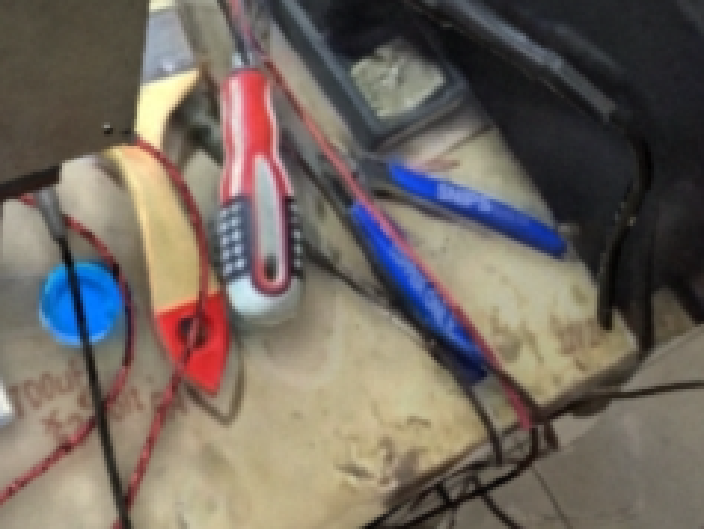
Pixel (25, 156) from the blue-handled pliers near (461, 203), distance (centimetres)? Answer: 22.0 centimetres.
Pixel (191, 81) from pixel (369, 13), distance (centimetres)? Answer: 11.3 centimetres.
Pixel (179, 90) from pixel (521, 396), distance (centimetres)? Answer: 19.6 centimetres.
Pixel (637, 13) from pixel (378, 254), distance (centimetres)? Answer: 14.4 centimetres.
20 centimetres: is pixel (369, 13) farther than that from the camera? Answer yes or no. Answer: Yes.
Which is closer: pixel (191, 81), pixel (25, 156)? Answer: Pixel (25, 156).
